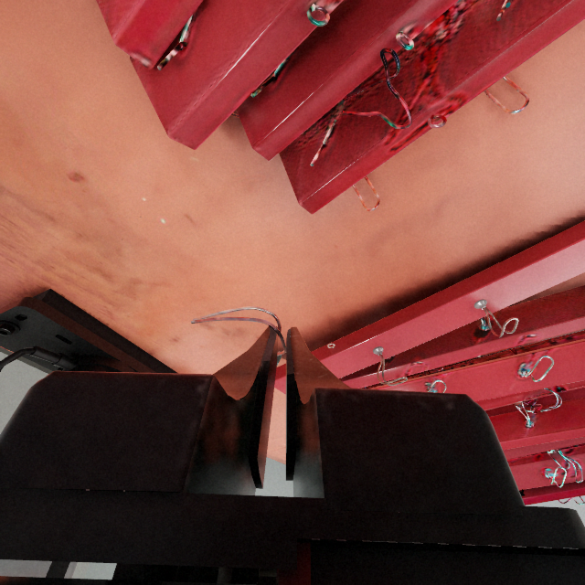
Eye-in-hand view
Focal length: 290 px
The offset in depth of the red bar at (456,303) relative to pixel (153,59) is 12.7 centimetres.
The vector from the red bar at (456,303) to the hook at (278,332) has a length of 17.8 centimetres.
Along the camera's viewing axis, pixel (332,119) is 15.1 centimetres out.
The camera is separated from pixel (548,381) by 30.1 centimetres.
Along the camera's viewing axis, the hook at (278,332) is 13.2 centimetres out.
Depth-wise, pixel (441,298) exceeds pixel (356,175) by 9.7 centimetres.
